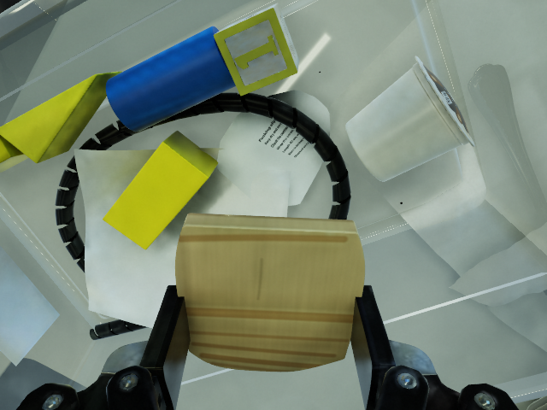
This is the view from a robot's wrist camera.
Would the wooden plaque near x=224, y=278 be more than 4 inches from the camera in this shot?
yes
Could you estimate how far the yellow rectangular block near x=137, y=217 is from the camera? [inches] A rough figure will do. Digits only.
9
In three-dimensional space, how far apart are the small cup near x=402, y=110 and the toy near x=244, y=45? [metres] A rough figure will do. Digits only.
0.08
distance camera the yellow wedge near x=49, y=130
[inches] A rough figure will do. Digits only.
8
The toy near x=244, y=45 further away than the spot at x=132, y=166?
no
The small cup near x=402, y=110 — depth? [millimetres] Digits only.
185
